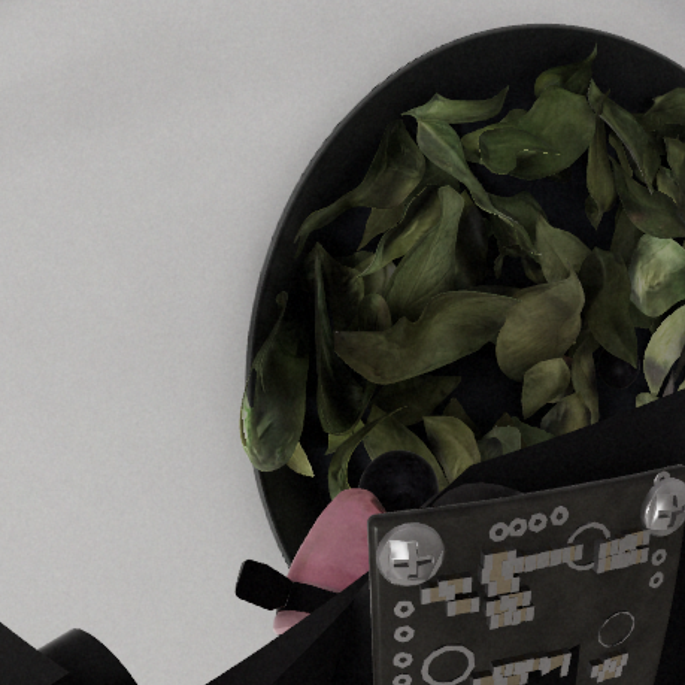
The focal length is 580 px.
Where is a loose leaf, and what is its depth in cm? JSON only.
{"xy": [446, 315], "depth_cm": 16.6}
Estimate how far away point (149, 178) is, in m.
0.17
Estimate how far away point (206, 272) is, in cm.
17.3
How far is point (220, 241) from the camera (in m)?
0.17
